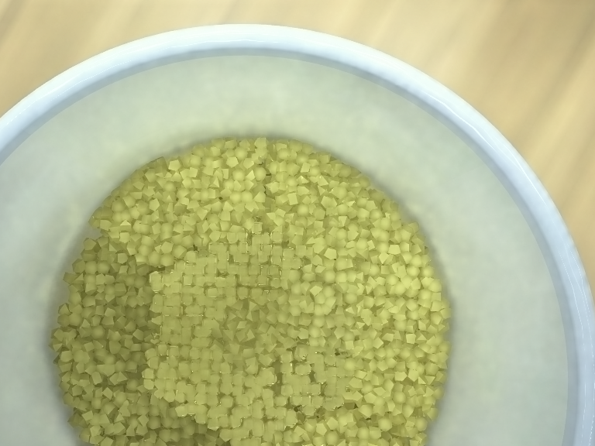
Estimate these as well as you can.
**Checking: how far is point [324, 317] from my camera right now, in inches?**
That's 5.7 in.

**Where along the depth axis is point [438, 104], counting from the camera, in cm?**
It's 9.6 cm away.

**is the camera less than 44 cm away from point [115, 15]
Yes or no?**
Yes

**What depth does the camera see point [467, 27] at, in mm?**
It's 181 mm away.

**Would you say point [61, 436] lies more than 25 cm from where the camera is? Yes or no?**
No

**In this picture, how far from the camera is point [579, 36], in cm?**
Approximately 18.2 cm.

